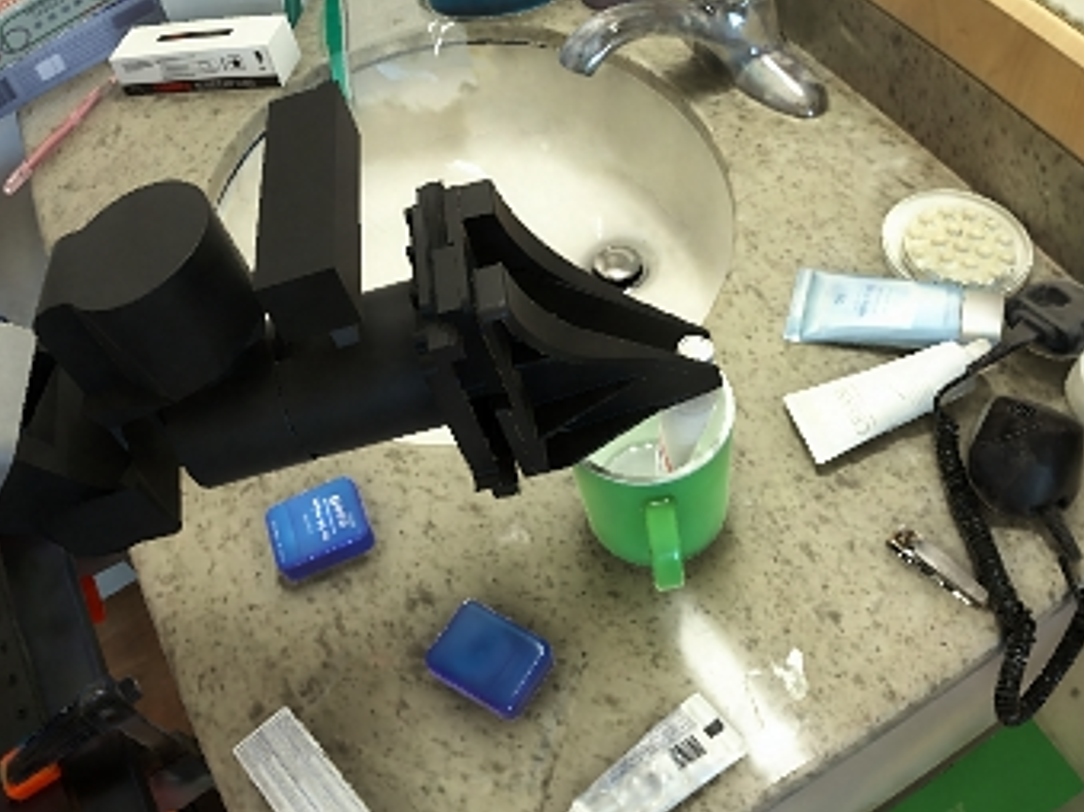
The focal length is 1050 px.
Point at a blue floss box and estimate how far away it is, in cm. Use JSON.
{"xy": [295, 535], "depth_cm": 50.4}
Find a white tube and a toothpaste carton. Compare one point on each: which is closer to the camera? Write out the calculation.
White tube: at (912, 394), depth ≈ 52.7 cm
Toothpaste carton: at (292, 778), depth ≈ 43.0 cm
Depths: 43.0 < 52.7
Answer: toothpaste carton
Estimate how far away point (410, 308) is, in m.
0.353
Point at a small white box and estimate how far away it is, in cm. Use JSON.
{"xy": [225, 49], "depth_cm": 68.7}
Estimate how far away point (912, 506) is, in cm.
52.1
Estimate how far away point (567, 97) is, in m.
0.804
